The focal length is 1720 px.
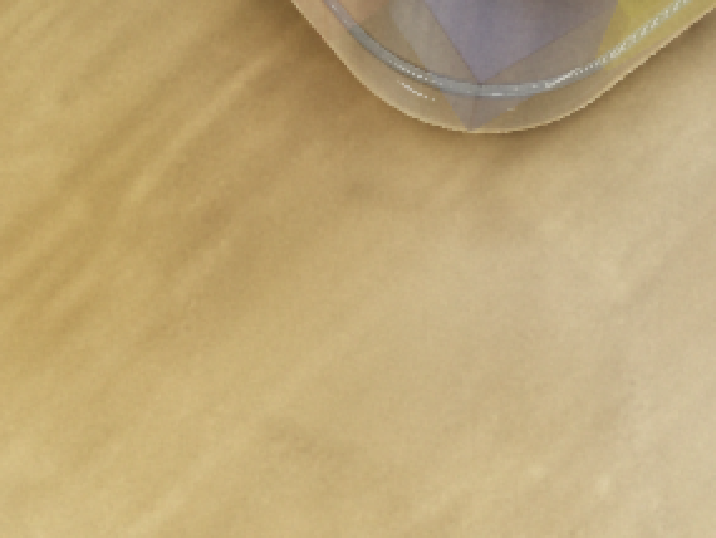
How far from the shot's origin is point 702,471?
274 millimetres

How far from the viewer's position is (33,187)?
0.930 ft

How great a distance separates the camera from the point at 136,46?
28.9cm

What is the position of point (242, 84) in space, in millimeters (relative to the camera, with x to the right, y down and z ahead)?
(-19, -31, 287)

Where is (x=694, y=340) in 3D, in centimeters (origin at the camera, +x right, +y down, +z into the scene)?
(5.4, 1.2, 27.8)

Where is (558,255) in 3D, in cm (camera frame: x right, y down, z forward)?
(3.3, -0.2, 28.1)

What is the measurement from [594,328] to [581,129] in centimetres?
3.4

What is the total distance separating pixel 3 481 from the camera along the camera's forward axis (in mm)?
273

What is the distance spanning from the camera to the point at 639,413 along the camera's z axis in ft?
0.904

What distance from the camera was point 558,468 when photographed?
0.897 feet

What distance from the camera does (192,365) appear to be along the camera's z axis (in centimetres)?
27.7

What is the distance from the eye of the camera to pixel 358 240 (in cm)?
28.2

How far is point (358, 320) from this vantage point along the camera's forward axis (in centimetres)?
27.9

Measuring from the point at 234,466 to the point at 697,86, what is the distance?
0.325ft
